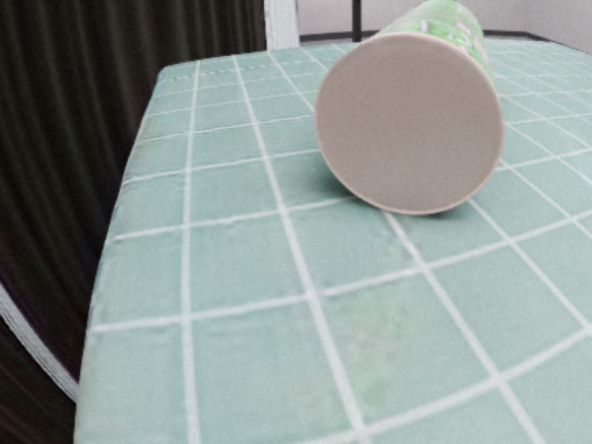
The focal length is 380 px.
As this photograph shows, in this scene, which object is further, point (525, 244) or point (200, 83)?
point (200, 83)

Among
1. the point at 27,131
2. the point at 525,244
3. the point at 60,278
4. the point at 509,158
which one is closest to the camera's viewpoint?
the point at 525,244

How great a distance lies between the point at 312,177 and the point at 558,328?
4.77 inches

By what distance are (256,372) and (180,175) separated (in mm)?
117

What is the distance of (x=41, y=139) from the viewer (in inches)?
14.38

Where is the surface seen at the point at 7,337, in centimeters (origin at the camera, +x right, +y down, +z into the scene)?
(-38.3, 16.3, 39.4)

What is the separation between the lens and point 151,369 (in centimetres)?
9.9

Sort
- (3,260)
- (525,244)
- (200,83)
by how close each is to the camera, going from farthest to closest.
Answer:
(3,260), (200,83), (525,244)

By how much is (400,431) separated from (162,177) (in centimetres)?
15.6

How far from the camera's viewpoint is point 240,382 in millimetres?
96

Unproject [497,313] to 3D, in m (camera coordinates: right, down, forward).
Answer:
(0.061, 0.030, 0.105)

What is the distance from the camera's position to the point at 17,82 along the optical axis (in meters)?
0.318

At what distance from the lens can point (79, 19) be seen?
1.076 ft

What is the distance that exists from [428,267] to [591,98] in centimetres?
28.0

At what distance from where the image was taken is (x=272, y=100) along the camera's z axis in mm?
263

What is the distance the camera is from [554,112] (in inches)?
8.99

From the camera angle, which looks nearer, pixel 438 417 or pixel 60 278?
pixel 438 417

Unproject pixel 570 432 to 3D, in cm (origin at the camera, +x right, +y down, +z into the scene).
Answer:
(6.8, 5.6, 7.0)

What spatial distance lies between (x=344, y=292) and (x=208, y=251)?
52 mm

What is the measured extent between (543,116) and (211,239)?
0.235 metres

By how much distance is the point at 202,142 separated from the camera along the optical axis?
21.3cm

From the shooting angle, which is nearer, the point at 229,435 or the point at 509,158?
the point at 229,435

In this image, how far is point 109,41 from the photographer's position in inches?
14.27
